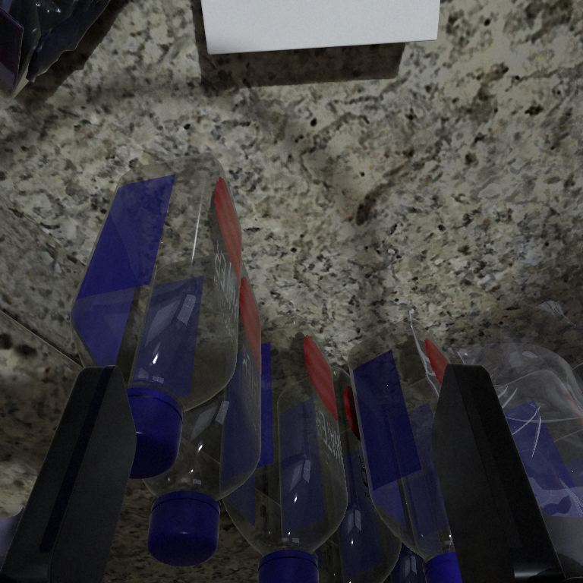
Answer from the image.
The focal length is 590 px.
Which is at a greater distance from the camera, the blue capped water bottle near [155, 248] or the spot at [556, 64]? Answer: That's the spot at [556, 64].
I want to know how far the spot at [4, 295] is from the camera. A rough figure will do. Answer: Around 12 inches.
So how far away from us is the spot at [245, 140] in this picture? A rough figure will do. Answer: 13 inches.
